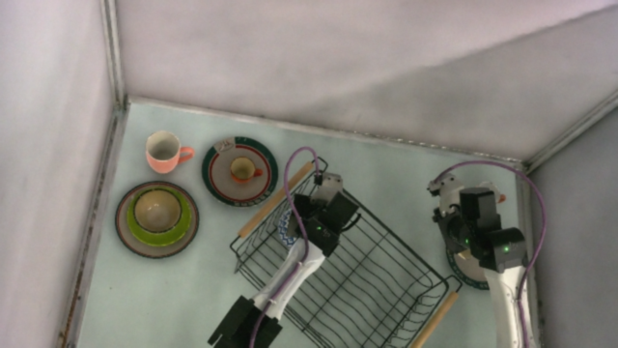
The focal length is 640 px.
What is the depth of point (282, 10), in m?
1.339
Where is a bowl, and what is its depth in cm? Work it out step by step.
Position in the image: (150, 216)
Opposite edges: (141, 194), (174, 228)
Size in pixels = √((174 − 141)² + (228 − 194)²) = 47 px
Actual size ≈ 11.4 cm
Depth = focal length × actual size ÷ size in pixels = 640 × 11.4 ÷ 47 = 155.2 cm
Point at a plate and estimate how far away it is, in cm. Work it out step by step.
Position in the image: (181, 243)
Opposite edges: (115, 219), (199, 219)
Size in pixels = 199 − 115 = 84 px
Actual size ≈ 20.0 cm
Depth = focal length × actual size ÷ size in pixels = 640 × 20.0 ÷ 84 = 152.4 cm
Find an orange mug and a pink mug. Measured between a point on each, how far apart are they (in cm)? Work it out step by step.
Orange mug: at (243, 174), depth ≈ 165.6 cm
Pink mug: at (158, 157), depth ≈ 163.2 cm
Difference in the image plane ≈ 22.0 cm
Depth difference = 165.6 − 163.2 = 2.4 cm
Total distance = √(difference in the image plane² + depth difference²) = √(22.0² + 2.4²) = 22.1 cm
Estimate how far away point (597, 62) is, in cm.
143.8
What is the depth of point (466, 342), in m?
1.619
